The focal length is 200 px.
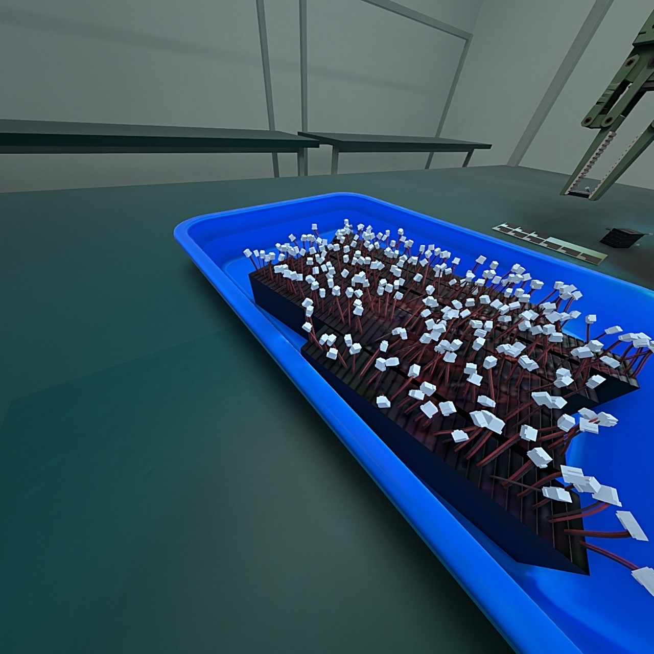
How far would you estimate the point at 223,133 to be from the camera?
4.414ft

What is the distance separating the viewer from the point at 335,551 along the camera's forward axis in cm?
8.6

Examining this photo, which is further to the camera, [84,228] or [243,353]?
[84,228]

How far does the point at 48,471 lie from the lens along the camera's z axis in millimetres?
99

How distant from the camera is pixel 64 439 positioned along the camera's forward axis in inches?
4.26

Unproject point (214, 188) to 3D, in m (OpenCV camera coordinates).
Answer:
(-0.249, -0.306, 0.451)

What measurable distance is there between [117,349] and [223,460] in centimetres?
12.0

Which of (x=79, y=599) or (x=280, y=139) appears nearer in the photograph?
(x=79, y=599)

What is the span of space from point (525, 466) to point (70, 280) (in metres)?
0.36

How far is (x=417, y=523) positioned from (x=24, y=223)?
20.89 inches

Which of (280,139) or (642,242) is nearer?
(642,242)

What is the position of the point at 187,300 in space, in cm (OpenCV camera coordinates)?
(-13.0, -2.5, 19.0)

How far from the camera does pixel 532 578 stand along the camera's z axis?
8.2cm

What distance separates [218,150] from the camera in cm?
130.3

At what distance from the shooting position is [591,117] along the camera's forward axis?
259 millimetres

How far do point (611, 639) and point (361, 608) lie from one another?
0.253ft

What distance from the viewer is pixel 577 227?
1.340 feet
